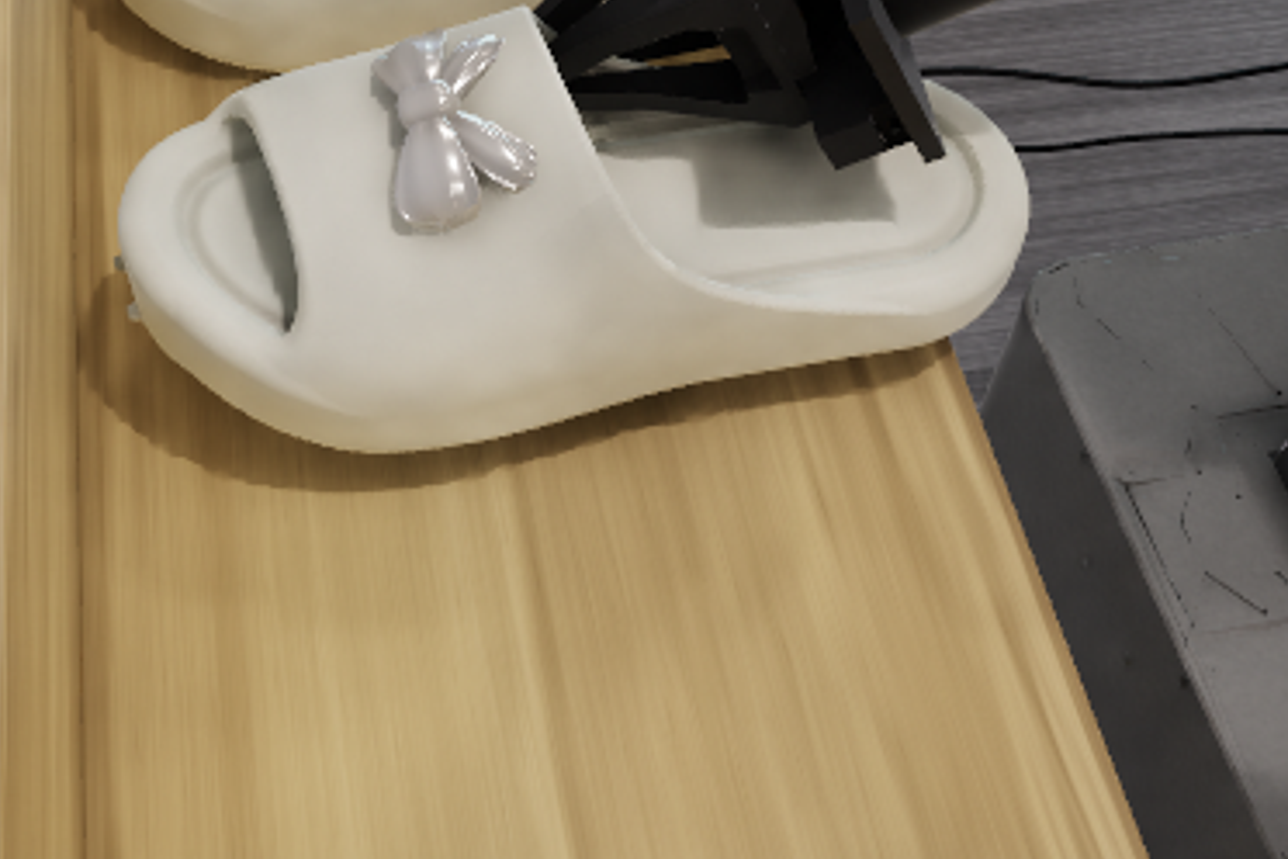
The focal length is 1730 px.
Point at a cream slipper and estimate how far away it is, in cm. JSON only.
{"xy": [517, 219], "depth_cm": 40.4}
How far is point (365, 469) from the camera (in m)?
0.458
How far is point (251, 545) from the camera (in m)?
0.443
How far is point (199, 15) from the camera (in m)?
0.519
